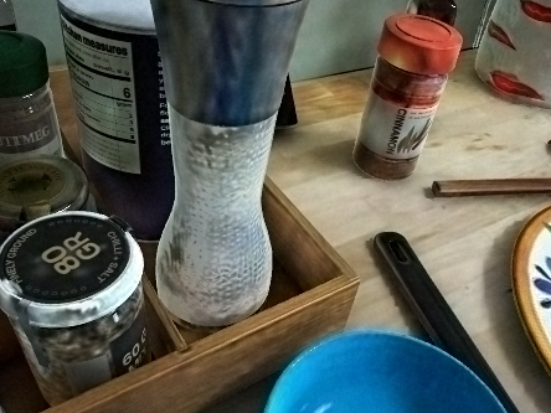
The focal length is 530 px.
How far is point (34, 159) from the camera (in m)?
0.257
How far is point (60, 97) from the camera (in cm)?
39.7
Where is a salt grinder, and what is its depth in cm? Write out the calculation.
Pixel: (220, 247)
Endpoints: (170, 216), (265, 223)
Span in pixels = √((265 − 170)² + (223 − 216)²) = 95 px
Actual span ≈ 4.8 cm
Depth = focal length × actual span ÷ span in pixels = 530 × 4.8 ÷ 95 = 26.8 cm
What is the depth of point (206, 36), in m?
0.182
